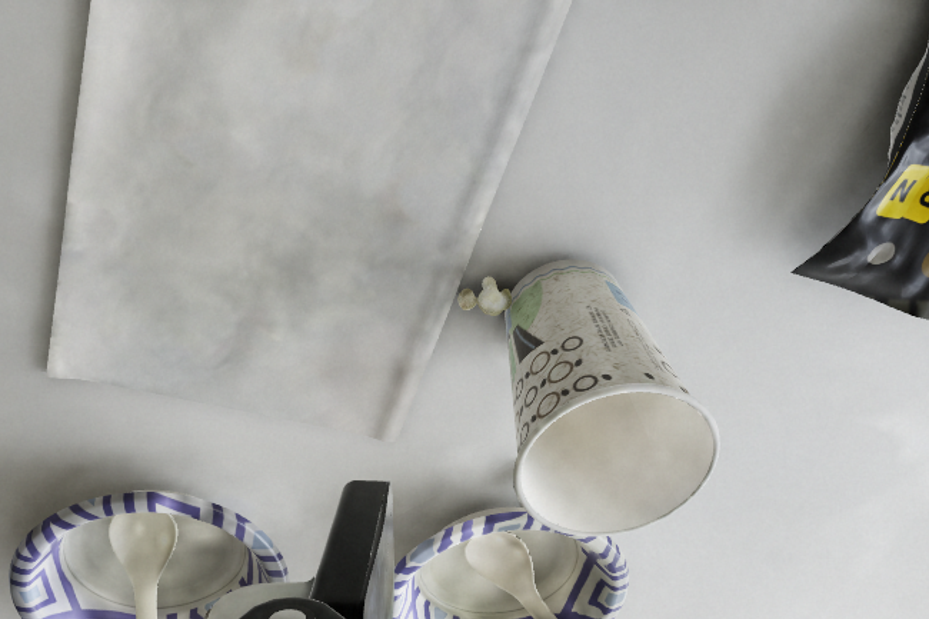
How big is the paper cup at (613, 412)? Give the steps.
True size ≈ 12.6 cm
Endpoints: (606, 270), (620, 533)
Size in pixels = √((620 - 606)² + (533 - 270)²) = 263 px
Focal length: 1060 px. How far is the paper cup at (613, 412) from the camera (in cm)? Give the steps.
Depth = focal length × true size / size in pixels = 1060 × 12.6 / 263 = 50.8 cm
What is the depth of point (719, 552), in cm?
68.3
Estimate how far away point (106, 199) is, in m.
0.462
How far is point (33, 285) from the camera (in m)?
0.489
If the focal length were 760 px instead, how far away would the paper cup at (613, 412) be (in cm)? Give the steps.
Depth = focal length × true size / size in pixels = 760 × 12.6 / 263 = 36.4 cm
